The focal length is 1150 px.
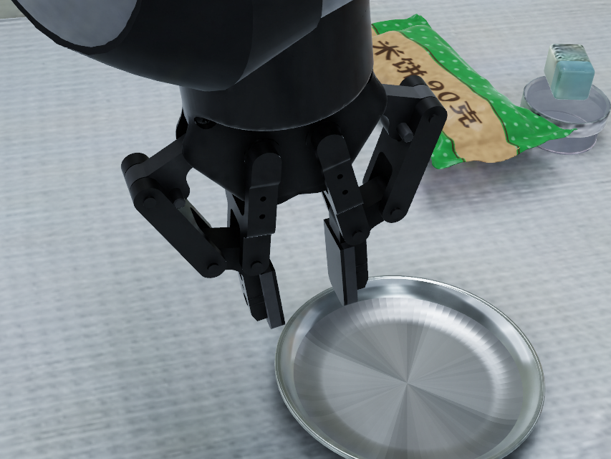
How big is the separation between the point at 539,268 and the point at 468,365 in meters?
0.099

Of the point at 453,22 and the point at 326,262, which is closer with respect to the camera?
the point at 326,262

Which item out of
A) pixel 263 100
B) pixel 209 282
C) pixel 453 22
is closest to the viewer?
pixel 263 100

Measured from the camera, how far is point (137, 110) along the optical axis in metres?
0.766

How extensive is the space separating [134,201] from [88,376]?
0.565 ft

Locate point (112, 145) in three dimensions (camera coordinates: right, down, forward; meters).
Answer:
(-0.123, -0.054, 0.734)

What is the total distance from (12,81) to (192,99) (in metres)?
0.398

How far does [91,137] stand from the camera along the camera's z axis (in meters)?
0.739

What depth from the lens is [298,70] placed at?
396 mm

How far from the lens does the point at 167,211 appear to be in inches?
17.70

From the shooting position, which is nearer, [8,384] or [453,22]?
[8,384]

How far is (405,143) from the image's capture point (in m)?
0.473

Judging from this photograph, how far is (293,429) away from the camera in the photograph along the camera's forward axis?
56.5 cm

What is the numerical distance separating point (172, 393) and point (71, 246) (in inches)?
4.98

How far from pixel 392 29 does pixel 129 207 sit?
0.263 m

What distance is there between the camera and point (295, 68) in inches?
15.56

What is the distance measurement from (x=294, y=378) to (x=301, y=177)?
5.99 inches

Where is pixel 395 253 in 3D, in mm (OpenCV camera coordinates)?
(53, 14, 673)

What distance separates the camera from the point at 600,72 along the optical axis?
2.767 feet

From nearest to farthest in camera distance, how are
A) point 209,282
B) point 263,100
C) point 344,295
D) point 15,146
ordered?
point 263,100, point 344,295, point 209,282, point 15,146

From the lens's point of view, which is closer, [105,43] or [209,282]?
[105,43]

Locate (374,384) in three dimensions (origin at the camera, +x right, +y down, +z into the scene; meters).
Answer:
(0.036, 0.079, 0.587)

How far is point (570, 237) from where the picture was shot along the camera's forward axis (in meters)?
0.695
